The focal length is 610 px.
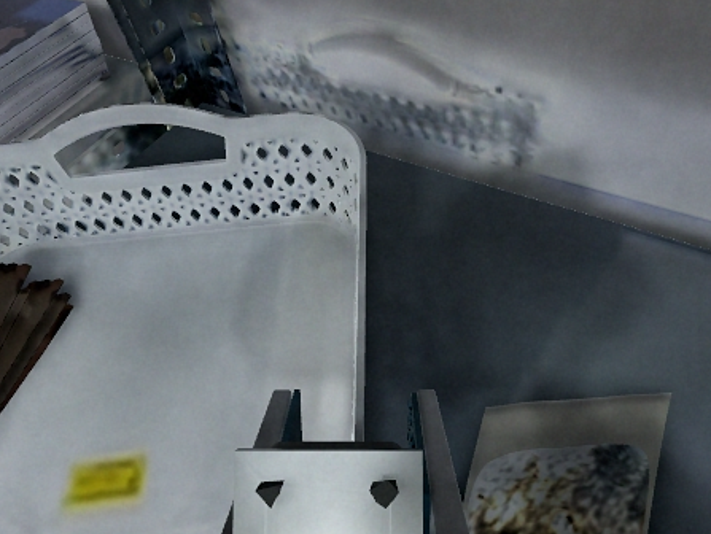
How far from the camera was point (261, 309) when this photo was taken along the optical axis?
1.079 ft

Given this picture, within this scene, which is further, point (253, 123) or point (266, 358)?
point (253, 123)

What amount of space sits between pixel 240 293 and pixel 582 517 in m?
0.203

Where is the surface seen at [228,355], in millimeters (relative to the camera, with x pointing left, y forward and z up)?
(65, 313, -45)

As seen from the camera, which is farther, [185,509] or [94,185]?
[94,185]

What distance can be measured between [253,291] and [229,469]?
0.101 metres

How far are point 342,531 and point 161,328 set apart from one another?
0.265 meters

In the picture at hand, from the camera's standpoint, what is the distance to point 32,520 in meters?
0.272

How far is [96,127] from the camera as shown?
33.9cm

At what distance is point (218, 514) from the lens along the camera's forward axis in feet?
0.851

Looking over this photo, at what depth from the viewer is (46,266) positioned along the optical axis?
1.241 ft

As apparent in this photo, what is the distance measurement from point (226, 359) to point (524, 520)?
161mm

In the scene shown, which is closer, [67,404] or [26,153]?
[67,404]

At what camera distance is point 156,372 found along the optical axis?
0.313m

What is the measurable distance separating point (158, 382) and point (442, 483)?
0.643 feet

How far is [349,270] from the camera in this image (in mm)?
336

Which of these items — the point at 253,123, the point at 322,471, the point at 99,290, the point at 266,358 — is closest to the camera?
the point at 322,471

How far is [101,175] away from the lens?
0.357m

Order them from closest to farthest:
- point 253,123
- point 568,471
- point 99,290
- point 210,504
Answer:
1. point 568,471
2. point 210,504
3. point 253,123
4. point 99,290

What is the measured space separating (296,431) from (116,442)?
0.139m

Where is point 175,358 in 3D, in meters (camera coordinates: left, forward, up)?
(0.092, 0.317, -0.047)

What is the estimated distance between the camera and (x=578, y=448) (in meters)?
0.249

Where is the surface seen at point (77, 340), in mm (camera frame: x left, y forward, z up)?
(151, 335, -40)
